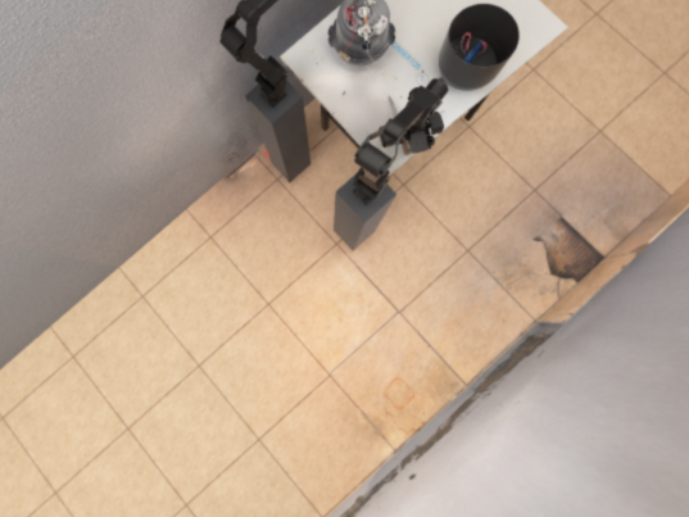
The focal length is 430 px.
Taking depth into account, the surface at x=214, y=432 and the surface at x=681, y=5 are 3.1 m apart.
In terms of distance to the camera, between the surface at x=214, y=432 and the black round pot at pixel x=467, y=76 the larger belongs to the surface at x=214, y=432.
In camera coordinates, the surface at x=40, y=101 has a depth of 1.0 m.
